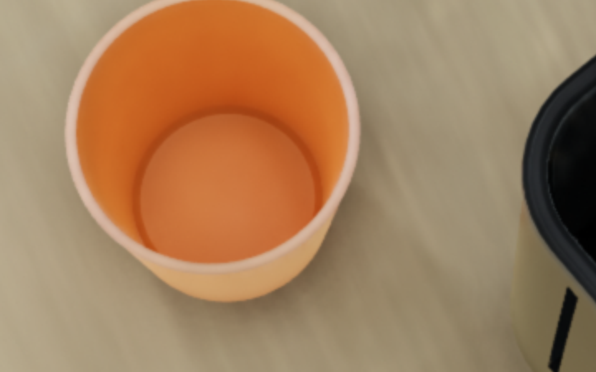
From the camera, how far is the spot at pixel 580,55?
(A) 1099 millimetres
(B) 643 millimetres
B
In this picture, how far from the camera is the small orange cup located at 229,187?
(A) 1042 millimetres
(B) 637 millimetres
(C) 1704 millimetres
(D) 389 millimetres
B
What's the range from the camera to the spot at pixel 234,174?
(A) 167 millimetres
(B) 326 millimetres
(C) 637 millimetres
C
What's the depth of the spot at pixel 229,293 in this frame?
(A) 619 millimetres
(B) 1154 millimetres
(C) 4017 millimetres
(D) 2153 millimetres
A
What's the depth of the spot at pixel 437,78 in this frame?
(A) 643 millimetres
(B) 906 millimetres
A
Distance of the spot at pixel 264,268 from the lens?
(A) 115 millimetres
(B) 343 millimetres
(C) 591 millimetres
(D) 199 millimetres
C
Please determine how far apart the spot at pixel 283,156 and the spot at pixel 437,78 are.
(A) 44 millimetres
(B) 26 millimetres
B
